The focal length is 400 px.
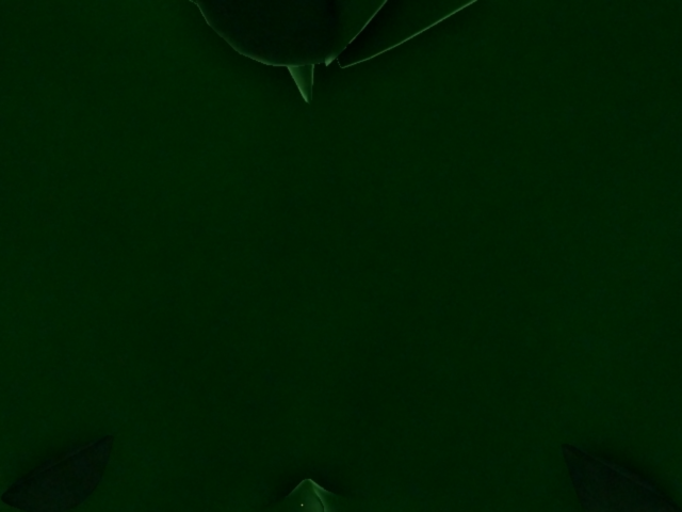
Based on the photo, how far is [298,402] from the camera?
0.256 ft

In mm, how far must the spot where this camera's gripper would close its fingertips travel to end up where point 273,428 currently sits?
14

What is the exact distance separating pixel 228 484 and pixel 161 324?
32 mm

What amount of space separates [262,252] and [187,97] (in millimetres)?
27

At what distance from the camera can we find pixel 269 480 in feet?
0.250

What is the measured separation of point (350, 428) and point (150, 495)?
36 millimetres

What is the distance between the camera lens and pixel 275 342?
74 mm

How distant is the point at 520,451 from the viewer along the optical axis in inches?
2.61

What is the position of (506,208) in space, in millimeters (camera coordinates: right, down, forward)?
(26, -8, 64)

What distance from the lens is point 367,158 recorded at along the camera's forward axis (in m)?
0.067

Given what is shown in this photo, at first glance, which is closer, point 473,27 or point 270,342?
point 473,27

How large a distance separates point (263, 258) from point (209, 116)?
0.080 ft

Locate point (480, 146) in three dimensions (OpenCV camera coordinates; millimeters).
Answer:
(22, -17, 62)

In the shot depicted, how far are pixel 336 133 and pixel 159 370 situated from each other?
0.050 m

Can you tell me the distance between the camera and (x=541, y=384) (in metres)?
0.064

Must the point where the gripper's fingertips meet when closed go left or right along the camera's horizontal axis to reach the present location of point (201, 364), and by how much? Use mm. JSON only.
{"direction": "left", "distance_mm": 26}

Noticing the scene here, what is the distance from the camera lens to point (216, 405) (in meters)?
0.075

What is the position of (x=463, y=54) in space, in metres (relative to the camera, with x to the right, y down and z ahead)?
(0.017, -0.028, 0.056)

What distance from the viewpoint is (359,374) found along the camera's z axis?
7.9 centimetres

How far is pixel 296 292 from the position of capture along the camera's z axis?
0.238 ft

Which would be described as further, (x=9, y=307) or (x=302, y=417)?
(x=302, y=417)

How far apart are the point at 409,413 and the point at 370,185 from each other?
4.5 centimetres

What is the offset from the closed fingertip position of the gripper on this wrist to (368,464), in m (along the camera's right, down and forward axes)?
(0.005, 0.008, 0.004)
